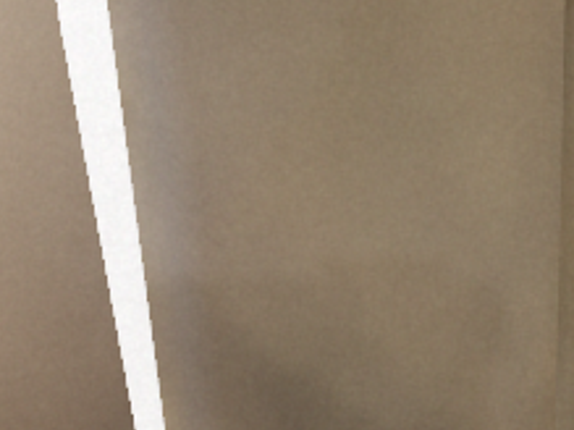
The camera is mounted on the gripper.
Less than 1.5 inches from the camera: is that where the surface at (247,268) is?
No.
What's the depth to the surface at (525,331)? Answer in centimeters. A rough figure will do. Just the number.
9
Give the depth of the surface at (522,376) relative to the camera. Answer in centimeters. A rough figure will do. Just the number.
9
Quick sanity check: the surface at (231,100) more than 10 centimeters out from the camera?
No.
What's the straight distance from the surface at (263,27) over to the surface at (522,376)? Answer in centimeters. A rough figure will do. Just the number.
3
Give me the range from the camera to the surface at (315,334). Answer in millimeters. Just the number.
87
